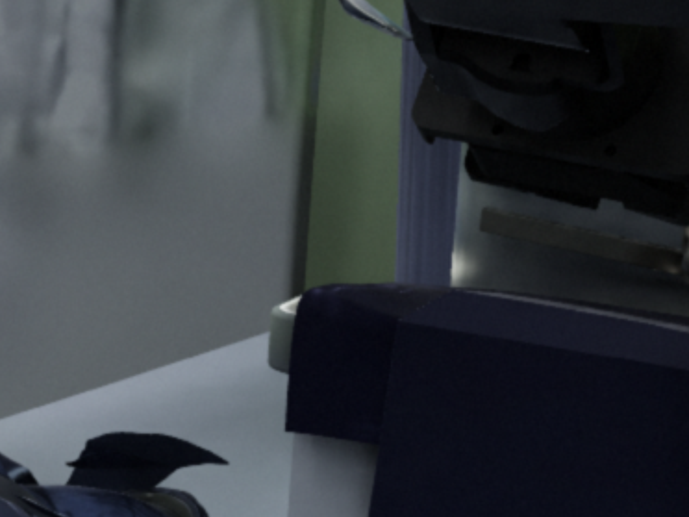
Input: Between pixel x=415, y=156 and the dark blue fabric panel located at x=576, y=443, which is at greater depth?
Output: pixel x=415, y=156
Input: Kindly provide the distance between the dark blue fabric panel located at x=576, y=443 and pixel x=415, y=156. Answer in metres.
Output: 0.46
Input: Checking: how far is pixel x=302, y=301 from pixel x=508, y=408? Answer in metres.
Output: 0.09
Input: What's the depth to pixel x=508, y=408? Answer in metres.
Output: 2.56
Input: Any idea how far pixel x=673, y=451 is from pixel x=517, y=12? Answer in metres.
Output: 0.32
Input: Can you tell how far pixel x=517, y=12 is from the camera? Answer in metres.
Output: 2.26
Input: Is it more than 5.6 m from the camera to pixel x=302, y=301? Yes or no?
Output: No.
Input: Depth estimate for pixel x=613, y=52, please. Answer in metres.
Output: 2.31
